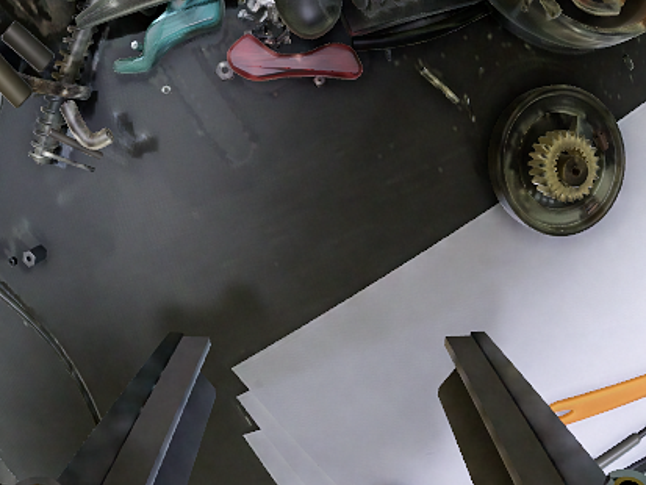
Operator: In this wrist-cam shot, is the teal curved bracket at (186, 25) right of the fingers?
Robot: no
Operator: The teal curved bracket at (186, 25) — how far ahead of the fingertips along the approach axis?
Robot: To be level with the teal curved bracket at (186, 25), the gripper must still advance 2.5 inches.
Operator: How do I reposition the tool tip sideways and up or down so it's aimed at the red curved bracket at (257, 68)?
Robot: Before approaching the red curved bracket at (257, 68), the arm must first move 1.0 inches left and 3.4 inches up.
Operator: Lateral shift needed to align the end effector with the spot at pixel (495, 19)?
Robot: Centering the tool tip on the spot at pixel (495, 19) calls for a sideways translation of 3.0 inches right.
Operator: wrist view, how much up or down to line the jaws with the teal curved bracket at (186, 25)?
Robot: The up/down move of the end effector in its own frame that lines it up with the teal curved bracket at (186, 25) is 4.1 inches up.
